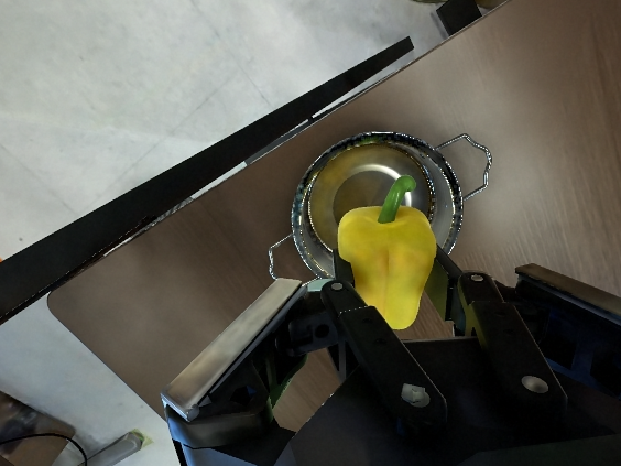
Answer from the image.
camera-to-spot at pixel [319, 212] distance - 22.7 centimeters.
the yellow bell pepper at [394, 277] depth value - 14.7 centimeters.
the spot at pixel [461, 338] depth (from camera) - 9.7 centimeters.
